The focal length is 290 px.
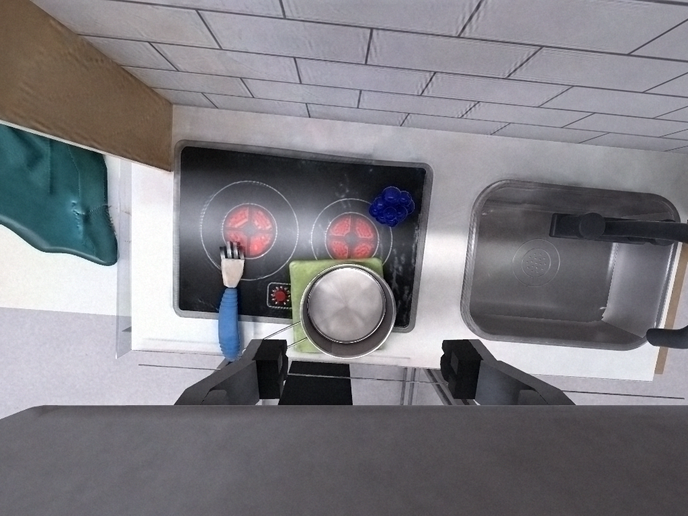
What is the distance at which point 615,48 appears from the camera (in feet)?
0.535

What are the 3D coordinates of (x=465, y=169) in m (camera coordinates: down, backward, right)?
(-0.099, -0.321, 0.136)

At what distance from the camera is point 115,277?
0.854 m

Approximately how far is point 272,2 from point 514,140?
283 millimetres

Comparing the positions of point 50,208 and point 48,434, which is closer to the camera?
point 48,434

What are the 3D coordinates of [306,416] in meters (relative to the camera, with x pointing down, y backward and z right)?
(0.039, -0.070, -0.009)

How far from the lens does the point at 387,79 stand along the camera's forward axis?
219mm

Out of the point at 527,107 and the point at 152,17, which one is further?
the point at 527,107

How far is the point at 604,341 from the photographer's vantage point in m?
0.347

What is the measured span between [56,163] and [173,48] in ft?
2.575

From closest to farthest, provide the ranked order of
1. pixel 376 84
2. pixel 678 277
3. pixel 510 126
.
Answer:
pixel 376 84 → pixel 510 126 → pixel 678 277

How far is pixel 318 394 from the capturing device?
1.874ft

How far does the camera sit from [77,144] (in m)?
0.206

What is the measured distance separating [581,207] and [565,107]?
0.641 ft

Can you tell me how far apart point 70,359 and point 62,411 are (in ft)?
3.767

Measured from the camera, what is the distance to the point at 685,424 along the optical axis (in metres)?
0.067

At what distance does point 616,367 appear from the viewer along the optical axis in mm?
353
